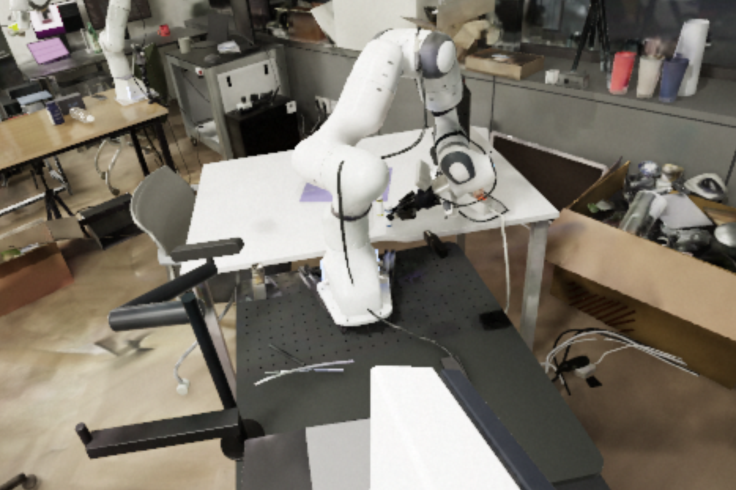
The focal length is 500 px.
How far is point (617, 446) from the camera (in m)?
1.656
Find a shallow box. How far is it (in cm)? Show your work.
Pixel: (524, 63)
Opposite edges: (466, 58), (541, 69)
Size in the image = sqrt((541 - 466)**2 + (69 - 58)**2) = 76 px
Physical size ~ 37.8 cm
Distance from the camera = focal length * physical size / size in the image = 500 * 37.8 / 76 = 248.7 cm
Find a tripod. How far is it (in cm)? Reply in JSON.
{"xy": [594, 14], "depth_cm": 224.1}
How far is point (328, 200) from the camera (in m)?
1.819
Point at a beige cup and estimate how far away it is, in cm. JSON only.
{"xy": [645, 74], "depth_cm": 204.2}
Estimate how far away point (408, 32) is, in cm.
112.6
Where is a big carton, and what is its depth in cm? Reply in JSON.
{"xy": [629, 260], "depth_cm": 171.5}
